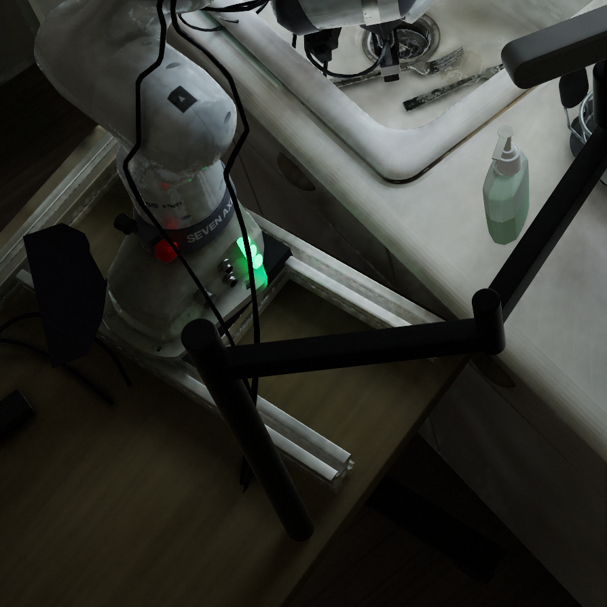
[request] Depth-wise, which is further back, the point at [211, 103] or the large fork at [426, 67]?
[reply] The large fork at [426, 67].
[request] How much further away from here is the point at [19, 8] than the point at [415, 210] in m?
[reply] 1.23 m.
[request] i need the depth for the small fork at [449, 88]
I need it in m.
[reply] 2.01 m.
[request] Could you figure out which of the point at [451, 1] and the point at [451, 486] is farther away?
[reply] The point at [451, 486].
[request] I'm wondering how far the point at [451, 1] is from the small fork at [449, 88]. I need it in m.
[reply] 0.17 m.
